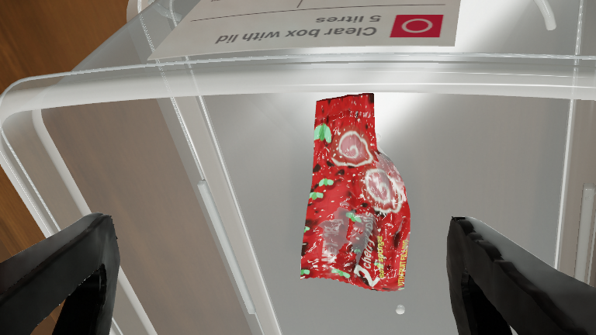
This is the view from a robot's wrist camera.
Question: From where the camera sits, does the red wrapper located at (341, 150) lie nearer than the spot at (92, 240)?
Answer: Nope

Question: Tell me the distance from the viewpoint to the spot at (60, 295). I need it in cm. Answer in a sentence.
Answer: From the viewpoint of this photo, the spot at (60, 295) is 11.3 cm away.

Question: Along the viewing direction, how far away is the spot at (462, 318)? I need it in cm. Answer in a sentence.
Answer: In camera coordinates, the spot at (462, 318) has a depth of 13.5 cm.

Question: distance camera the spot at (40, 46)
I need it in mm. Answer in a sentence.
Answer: The distance from the camera to the spot at (40, 46) is 304 mm.

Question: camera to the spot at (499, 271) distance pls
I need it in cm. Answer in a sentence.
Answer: In camera coordinates, the spot at (499, 271) has a depth of 11.0 cm.

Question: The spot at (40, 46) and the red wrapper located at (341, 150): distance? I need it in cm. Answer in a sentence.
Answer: The direct distance between the spot at (40, 46) and the red wrapper located at (341, 150) works out to 15.2 cm.

